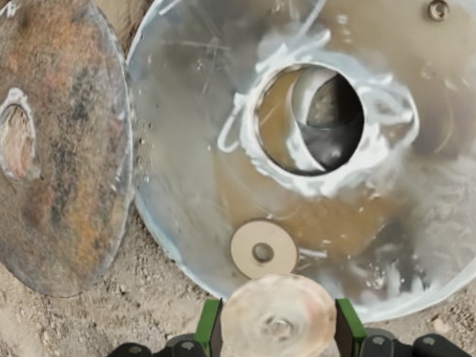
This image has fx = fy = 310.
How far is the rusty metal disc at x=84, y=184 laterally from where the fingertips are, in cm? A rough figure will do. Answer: 17 cm left
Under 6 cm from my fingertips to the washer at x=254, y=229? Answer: No
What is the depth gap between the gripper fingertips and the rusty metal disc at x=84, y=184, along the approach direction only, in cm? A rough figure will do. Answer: ~11 cm
